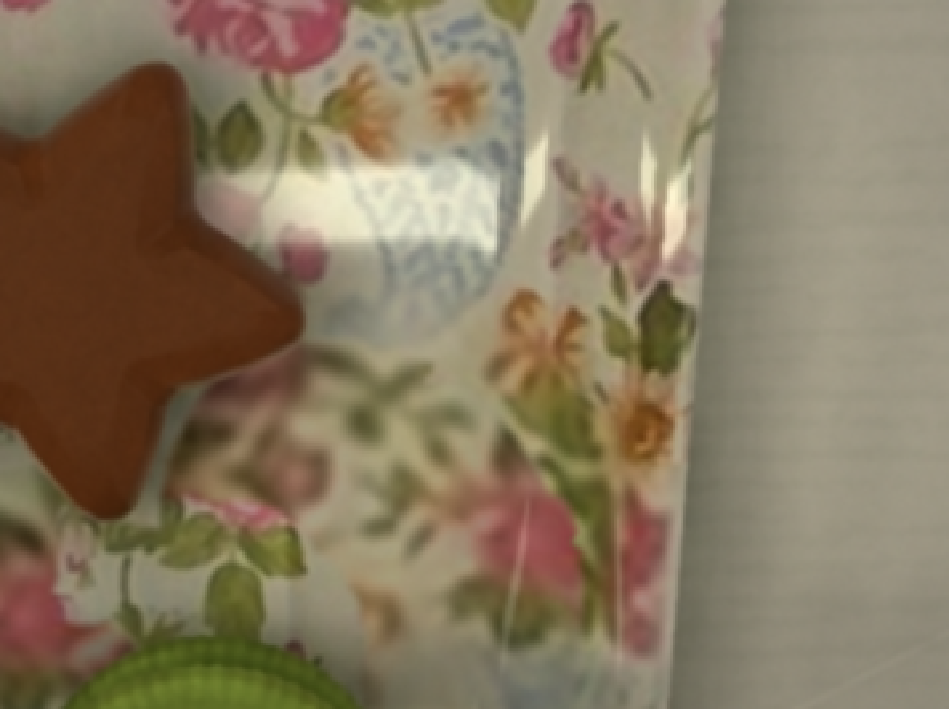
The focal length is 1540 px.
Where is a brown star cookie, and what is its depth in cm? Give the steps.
Location: (43, 277)
Opposite edges: (37, 135), (109, 522)
Size in the image = sqrt((109 - 37)^2 + (522 - 135)^2) = 394 px
Physical size: about 4.2 cm
Distance from the camera = focal length * physical size / size in the image = 1540 * 4.2 / 394 = 16.4 cm
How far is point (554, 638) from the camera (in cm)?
18.0
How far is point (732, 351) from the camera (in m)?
0.179
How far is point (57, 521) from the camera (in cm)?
18.1
